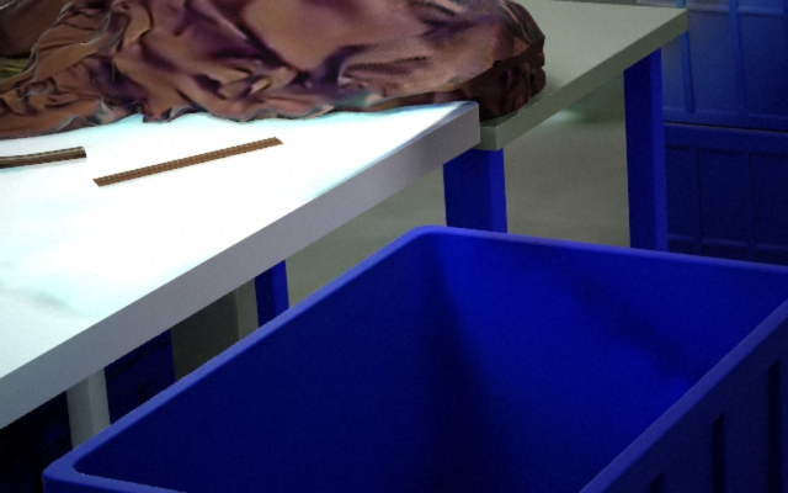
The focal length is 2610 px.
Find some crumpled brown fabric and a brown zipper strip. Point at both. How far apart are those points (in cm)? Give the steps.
Crumpled brown fabric: at (248, 97), depth ~ 266.2 cm
Brown zipper strip: at (117, 178), depth ~ 248.1 cm
Difference in the image plane ~ 14.3 cm
Depth difference = 266.2 - 248.1 = 18.1 cm
Total distance = sqrt(difference in the image plane**2 + depth difference**2) = sqrt(14.3**2 + 18.1**2) = 23.1 cm
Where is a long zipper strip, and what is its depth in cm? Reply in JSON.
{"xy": [67, 153], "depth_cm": 255.9}
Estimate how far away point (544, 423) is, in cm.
249.8
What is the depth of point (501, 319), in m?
2.486
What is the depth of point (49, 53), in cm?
276.0
